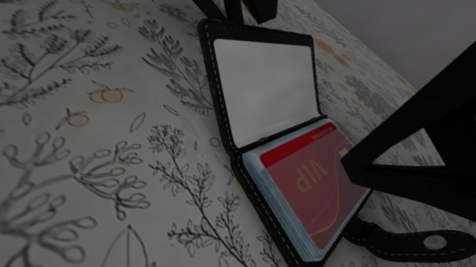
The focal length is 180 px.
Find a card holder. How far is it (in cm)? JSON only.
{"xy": [261, 76], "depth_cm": 11.8}
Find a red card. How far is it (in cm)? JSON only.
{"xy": [283, 149], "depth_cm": 11.0}
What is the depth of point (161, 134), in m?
0.10
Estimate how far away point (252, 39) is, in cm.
11.2
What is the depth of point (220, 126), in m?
0.10
